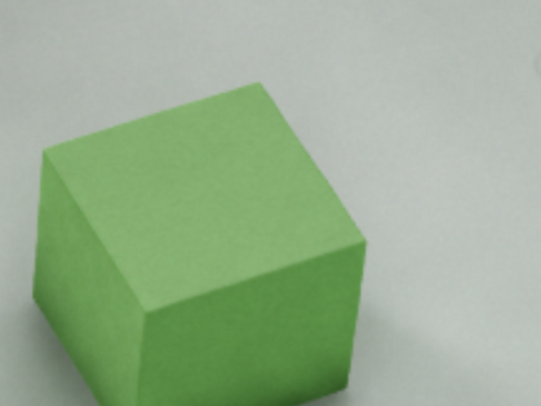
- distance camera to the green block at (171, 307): 69 centimeters
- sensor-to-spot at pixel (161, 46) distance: 76 centimeters
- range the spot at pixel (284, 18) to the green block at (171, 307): 10 centimeters
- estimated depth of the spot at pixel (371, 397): 72 centimeters
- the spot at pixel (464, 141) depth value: 75 centimeters
